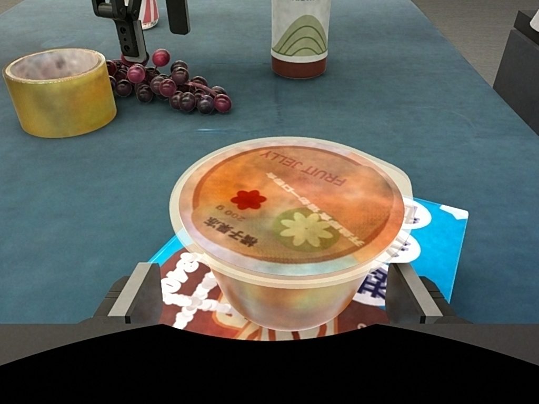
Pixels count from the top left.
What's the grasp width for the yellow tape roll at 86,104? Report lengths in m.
0.087 metres
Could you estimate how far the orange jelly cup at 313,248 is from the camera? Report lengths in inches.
5.9 inches
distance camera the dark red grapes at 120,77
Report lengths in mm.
499 millimetres
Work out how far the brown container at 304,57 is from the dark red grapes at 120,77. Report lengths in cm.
20.6 centimetres
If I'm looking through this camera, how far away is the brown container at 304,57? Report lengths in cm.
51.8 centimetres
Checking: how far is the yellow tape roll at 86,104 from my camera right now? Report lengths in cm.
41.6 centimetres
